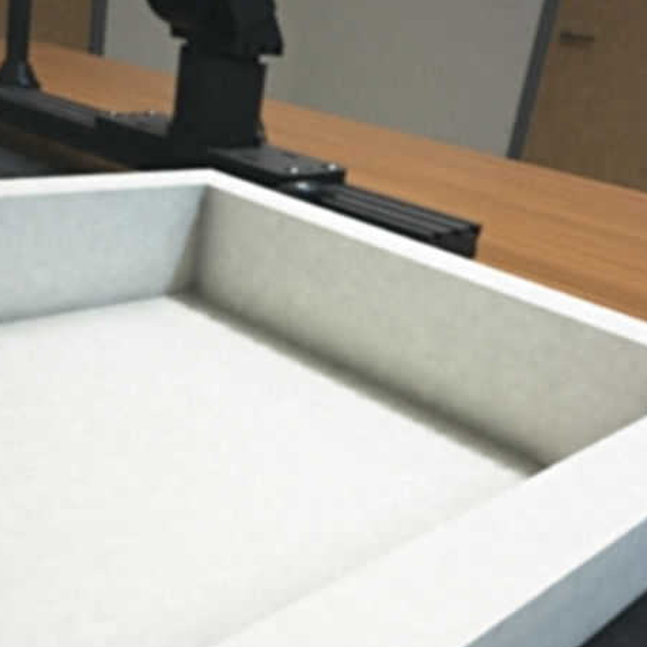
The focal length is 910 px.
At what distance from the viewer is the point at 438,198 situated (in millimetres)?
847

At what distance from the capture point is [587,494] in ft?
0.644

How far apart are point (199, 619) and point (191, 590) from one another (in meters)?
0.011

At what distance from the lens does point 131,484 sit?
26.8 cm

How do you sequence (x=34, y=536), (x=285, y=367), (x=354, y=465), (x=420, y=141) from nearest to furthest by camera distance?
(x=34, y=536) < (x=354, y=465) < (x=285, y=367) < (x=420, y=141)

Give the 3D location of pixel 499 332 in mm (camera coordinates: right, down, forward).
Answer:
(63, 3, 335)

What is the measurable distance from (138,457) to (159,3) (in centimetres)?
41.1

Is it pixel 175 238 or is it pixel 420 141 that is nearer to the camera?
pixel 175 238

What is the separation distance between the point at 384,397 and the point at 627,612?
0.417 ft

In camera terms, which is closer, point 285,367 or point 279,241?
point 285,367

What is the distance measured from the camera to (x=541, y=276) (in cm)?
64.0

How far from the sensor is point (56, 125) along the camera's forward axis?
28.47 inches

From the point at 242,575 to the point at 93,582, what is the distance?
39 mm

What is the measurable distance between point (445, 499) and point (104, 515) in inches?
4.27

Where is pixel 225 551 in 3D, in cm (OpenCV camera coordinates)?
(-2.7, 6.2, 24.5)

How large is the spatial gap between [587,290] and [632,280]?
6.3cm

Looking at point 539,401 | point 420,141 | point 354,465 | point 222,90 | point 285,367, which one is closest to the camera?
point 354,465

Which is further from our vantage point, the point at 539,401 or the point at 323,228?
the point at 323,228

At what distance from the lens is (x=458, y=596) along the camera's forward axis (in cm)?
15.3

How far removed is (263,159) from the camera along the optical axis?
0.608 metres

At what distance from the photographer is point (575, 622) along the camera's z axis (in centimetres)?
23.2

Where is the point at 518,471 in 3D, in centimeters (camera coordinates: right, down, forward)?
(6.7, 5.1, 32.2)

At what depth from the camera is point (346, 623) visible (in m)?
0.141
